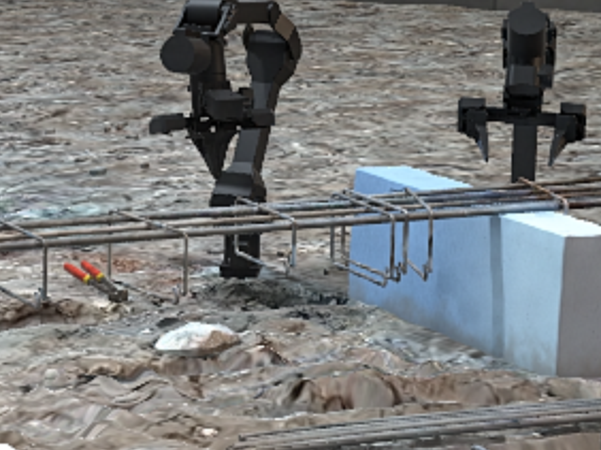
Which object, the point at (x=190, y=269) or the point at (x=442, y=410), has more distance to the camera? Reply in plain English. Probably the point at (x=190, y=269).
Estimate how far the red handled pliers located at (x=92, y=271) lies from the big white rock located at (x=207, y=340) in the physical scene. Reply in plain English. Just about 50 cm.
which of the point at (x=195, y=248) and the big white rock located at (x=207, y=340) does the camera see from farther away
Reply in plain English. The point at (x=195, y=248) is more distant.
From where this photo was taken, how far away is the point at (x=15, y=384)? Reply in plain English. It's about 403 cm away.
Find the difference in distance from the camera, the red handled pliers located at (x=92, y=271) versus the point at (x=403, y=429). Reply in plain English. Around 94 cm, I think.
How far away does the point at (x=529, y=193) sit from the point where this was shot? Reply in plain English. 436 cm.
